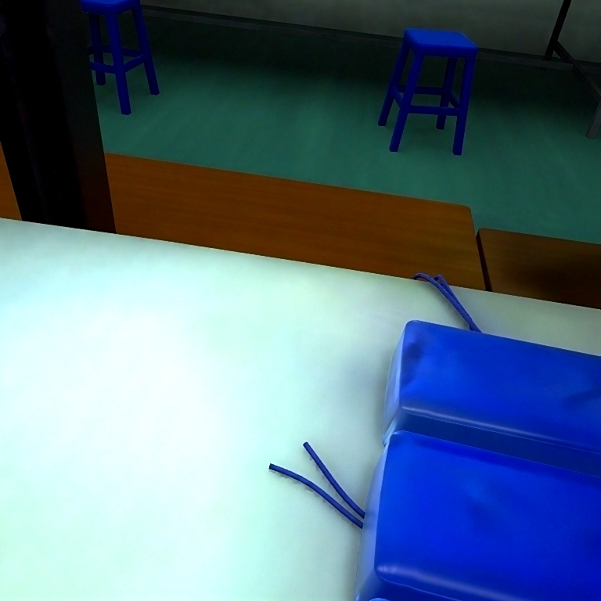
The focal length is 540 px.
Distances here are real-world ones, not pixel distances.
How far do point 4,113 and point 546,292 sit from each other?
0.89m

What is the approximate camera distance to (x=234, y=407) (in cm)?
30.3

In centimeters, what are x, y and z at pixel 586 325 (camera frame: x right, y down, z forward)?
(20.3, 1.7, 38.6)

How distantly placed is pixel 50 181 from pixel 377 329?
2.031 feet

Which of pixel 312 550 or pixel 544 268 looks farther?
pixel 544 268

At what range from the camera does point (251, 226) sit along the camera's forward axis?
41.27 inches

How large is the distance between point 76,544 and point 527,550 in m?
0.19

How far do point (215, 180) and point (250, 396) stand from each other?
3.081ft

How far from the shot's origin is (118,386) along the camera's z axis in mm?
307

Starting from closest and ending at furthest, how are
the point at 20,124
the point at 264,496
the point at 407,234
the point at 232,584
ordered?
the point at 232,584, the point at 264,496, the point at 20,124, the point at 407,234

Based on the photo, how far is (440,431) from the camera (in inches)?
10.67

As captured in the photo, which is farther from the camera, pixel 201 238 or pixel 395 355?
pixel 201 238

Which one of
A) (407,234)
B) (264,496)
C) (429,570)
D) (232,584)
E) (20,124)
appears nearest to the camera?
(429,570)

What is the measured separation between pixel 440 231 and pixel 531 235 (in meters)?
0.19

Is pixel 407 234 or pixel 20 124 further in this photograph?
pixel 407 234

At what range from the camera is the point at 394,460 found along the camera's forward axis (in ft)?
0.80

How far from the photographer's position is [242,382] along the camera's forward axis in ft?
1.04

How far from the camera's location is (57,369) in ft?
1.03

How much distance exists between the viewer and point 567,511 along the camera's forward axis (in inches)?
9.09

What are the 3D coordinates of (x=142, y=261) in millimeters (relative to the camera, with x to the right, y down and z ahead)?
(-116, -28, 400)

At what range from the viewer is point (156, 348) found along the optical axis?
333 mm

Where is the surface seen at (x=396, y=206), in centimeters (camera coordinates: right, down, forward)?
(20.4, -19.9, 115.7)

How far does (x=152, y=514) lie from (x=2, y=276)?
8.50 inches
